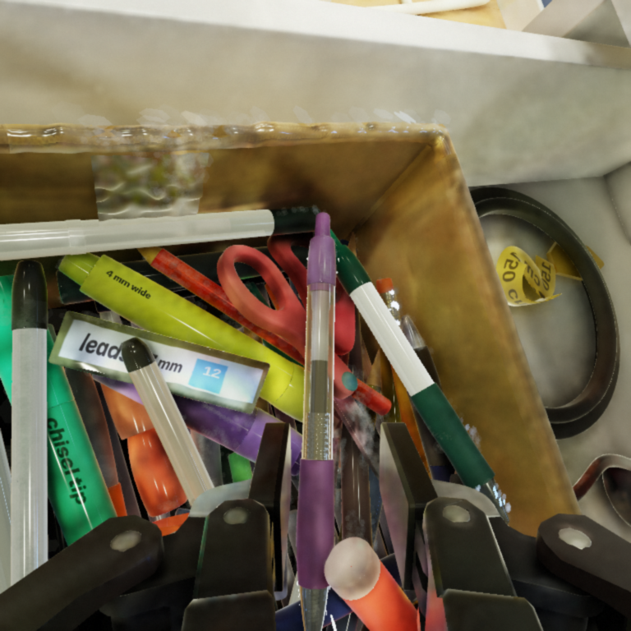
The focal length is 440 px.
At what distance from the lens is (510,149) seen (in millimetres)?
266

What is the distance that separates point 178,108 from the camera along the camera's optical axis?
0.147 meters

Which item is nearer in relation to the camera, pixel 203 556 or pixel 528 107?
pixel 203 556

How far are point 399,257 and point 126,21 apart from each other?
0.129 metres

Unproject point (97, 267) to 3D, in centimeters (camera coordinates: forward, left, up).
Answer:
(13.9, 6.8, 1.5)

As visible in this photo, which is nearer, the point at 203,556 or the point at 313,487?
the point at 203,556

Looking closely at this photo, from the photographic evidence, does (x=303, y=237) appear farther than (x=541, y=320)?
No

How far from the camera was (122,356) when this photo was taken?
13.3 cm

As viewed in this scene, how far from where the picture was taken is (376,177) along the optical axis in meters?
0.178

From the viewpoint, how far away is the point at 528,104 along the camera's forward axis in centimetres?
21.5

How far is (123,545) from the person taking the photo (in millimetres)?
75

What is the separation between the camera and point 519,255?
0.305 metres

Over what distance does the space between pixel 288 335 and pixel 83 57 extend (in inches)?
4.01

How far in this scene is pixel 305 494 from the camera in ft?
0.464

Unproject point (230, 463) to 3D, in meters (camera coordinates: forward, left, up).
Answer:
(0.166, 0.032, -0.055)

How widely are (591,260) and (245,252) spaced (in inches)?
11.10

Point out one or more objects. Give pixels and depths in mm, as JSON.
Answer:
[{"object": "black ring", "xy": [574, 423], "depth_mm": 282}, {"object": "scissors", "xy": [279, 245], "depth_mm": 174}, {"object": "purple pen", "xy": [320, 394], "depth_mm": 148}, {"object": "translucent grey pen", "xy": [29, 305], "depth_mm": 128}, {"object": "lead case", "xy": [233, 385], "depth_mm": 147}]
